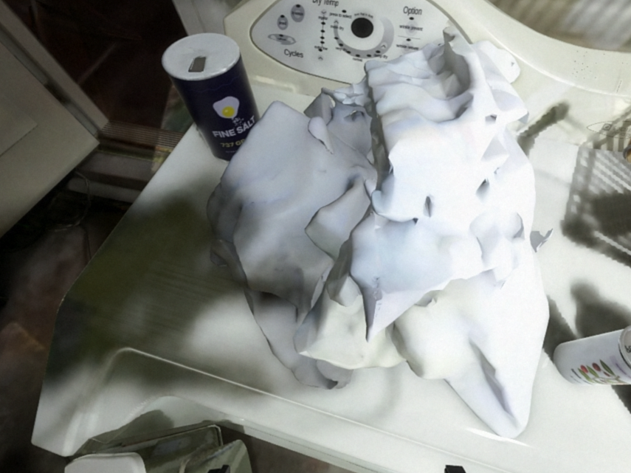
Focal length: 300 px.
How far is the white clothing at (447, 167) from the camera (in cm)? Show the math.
Actual size ≈ 30.4 cm
Opposite edges: (413, 371), (468, 42)
Apparent size = √((468 - 413)² + (371 - 42)²) = 334 px
Depth = focal length × actual size / apparent size = 300 × 30.4 / 334 = 27.3 cm
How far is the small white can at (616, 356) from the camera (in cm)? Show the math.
Actual size ≈ 4.6 cm
Opposite edges: (616, 330), (617, 384)
Apparent size = √((617 - 616)² + (384 - 330)²) = 54 px
Depth = focal length × actual size / apparent size = 300 × 4.6 / 54 = 25.6 cm
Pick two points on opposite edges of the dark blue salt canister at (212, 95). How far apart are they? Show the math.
Actual size ≈ 8.3 cm
Opposite edges: (188, 110), (247, 76)
Apparent size = √((247 - 188)² + (110 - 76)²) = 68 px
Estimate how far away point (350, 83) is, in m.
0.482
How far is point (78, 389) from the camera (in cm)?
33.2
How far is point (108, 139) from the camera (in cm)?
143.5
